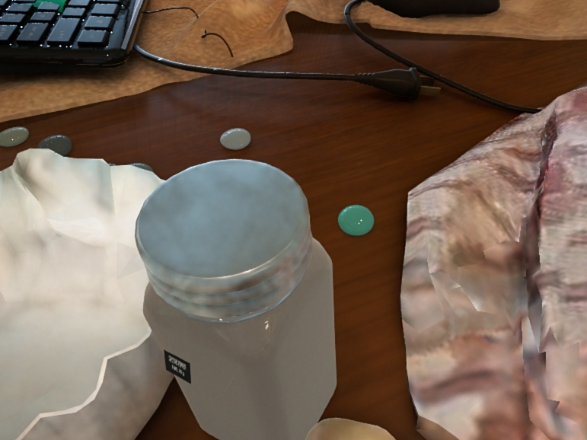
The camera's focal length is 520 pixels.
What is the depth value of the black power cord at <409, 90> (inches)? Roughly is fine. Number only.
13
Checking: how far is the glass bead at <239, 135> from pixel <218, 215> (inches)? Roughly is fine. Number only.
8
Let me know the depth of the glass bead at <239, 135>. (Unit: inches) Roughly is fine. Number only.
13
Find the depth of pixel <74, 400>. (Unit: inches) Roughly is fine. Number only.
8
